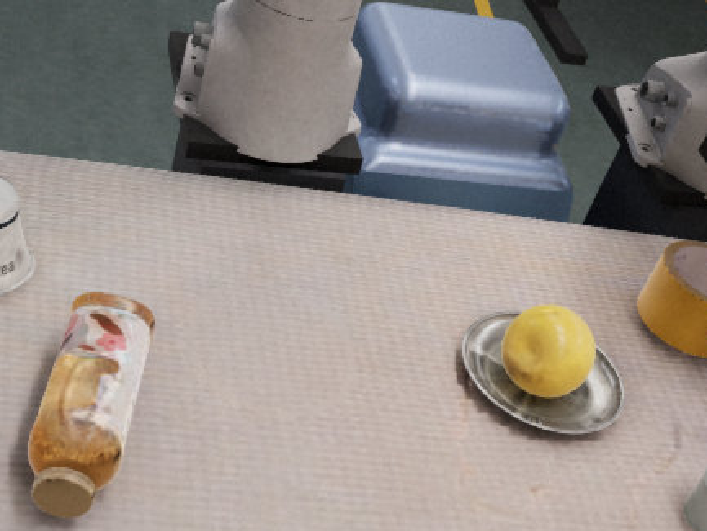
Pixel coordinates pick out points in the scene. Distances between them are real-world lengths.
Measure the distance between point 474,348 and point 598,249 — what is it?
238 mm

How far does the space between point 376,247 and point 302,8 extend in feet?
0.71

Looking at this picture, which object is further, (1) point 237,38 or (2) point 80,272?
(1) point 237,38

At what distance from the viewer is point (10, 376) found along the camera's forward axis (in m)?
0.82

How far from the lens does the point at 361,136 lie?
4.220ft

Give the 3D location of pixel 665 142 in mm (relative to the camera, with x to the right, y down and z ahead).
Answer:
(332, -130, 1269)

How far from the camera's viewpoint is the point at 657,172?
1255 millimetres

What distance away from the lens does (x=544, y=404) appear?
94.3cm

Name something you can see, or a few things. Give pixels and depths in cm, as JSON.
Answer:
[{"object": "amber drink bottle", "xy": [92, 389], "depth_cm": 74.8}, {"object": "yellow pear", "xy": [529, 355], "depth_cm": 91.7}, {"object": "small round container", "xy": [706, 525], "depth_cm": 86.8}]

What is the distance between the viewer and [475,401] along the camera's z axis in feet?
3.04

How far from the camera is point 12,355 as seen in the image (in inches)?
32.86

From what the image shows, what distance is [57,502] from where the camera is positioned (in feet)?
2.34

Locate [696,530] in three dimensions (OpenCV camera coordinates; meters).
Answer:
(0.254, 0.196, 0.875)

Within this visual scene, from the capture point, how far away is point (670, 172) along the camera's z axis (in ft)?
4.13

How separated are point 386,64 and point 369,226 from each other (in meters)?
0.28

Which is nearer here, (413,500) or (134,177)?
(413,500)

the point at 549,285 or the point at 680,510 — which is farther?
the point at 549,285

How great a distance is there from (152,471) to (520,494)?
270 millimetres
